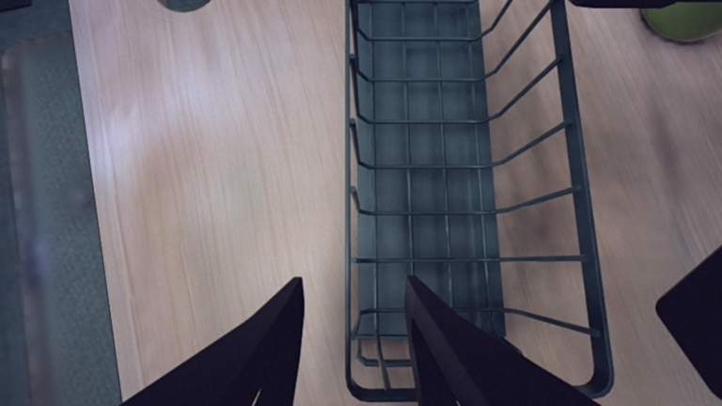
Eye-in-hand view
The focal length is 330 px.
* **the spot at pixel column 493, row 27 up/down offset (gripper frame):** Up 3.3 inches.
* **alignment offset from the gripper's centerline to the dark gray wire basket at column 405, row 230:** Right 1.2 inches / down 1.1 inches.
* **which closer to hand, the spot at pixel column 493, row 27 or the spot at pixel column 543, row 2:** The spot at pixel column 493, row 27.
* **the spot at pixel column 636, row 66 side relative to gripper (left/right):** Right.
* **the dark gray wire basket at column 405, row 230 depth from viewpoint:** 8.1 inches.
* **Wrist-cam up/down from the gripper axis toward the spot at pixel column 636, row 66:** Up.
